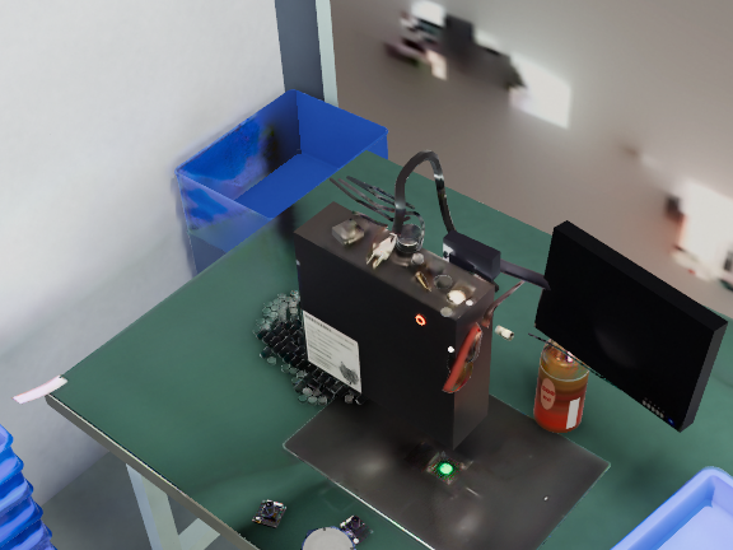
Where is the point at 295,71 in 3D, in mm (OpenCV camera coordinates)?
(-160, -460, 2540)

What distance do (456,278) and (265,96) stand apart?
50.23 inches

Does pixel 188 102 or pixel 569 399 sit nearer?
pixel 569 399

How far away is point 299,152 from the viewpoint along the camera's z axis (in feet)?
8.744

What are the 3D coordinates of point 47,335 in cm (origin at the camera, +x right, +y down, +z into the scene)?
(-66.5, 12.6, 234.0)

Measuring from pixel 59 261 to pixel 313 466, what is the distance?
2.910ft

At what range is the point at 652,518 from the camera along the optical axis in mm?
1487

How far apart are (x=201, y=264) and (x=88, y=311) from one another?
0.878ft

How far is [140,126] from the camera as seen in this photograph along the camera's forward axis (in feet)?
7.536

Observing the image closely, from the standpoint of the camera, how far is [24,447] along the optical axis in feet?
7.965

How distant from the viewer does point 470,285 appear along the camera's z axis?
1.393m

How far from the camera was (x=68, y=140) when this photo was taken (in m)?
2.163

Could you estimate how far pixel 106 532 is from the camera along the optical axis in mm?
2489

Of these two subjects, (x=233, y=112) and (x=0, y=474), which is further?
(x=233, y=112)

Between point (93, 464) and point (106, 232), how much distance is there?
61.3 cm

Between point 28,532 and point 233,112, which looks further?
point 233,112

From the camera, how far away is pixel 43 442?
2.468 metres
